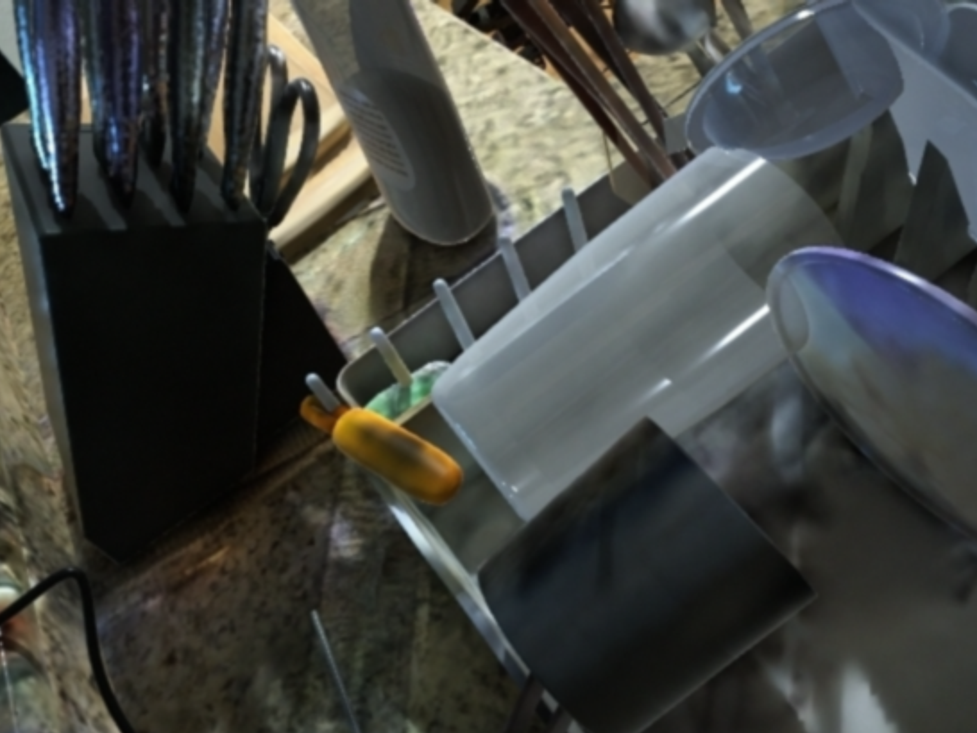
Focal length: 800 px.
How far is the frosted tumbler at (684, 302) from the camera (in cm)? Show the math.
Actual size ~ 17.0 cm
Edges: (480, 464), (813, 201)
Size in pixels = sqrt((813 - 480)**2 + (464 - 201)**2) = 424 px
Distance from the camera = focal length * actual size / size in pixels = 800 * 17.0 / 424 = 32.1 cm
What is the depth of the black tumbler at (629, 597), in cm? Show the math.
Actual size ~ 8.7 cm
Edges: (538, 681), (734, 502)
Size in pixels = sqrt((734 - 538)**2 + (681 - 502)**2) = 265 px
Distance from the camera = focal length * actual size / size in pixels = 800 * 8.7 / 265 = 26.3 cm
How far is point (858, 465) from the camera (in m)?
0.379
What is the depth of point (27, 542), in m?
0.497
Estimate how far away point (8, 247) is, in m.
0.801
